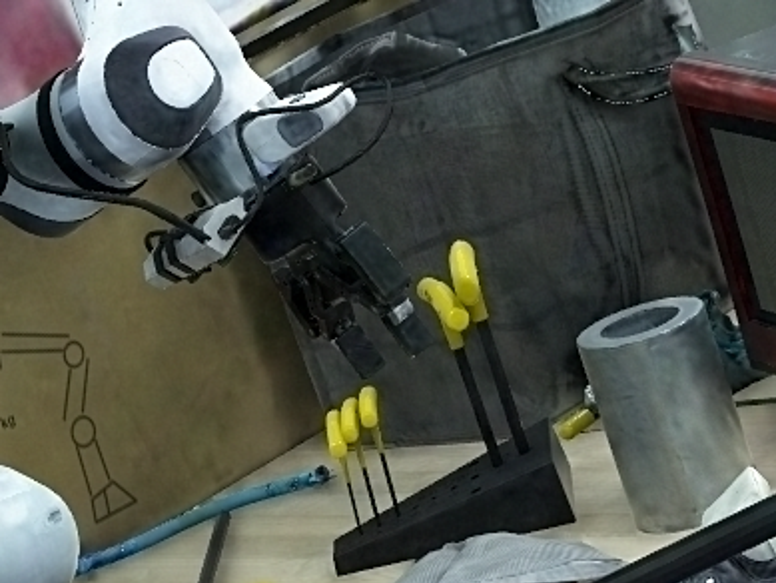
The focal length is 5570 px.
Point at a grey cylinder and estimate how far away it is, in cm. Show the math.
Pixel: (665, 410)
Opposite edges: (606, 436), (731, 395)
Apparent span = sqrt((731 - 606)**2 + (436 - 395)**2) = 132 px
Actual span ~ 9.9 cm
Depth = focal length * actual span / apparent span = 5570 * 9.9 / 132 = 417.8 cm
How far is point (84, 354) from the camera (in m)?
4.572
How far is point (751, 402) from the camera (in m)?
4.451
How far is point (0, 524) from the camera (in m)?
3.683
